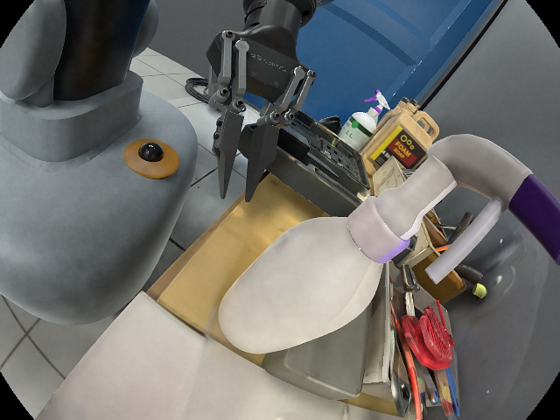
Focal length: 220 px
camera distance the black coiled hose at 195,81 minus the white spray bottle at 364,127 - 21in
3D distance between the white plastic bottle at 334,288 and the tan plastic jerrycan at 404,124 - 28in
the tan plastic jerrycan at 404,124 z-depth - 24in
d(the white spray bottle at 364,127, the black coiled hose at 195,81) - 44in
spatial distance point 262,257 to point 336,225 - 2in
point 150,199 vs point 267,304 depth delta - 6in
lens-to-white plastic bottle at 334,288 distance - 4in
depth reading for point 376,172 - 27in
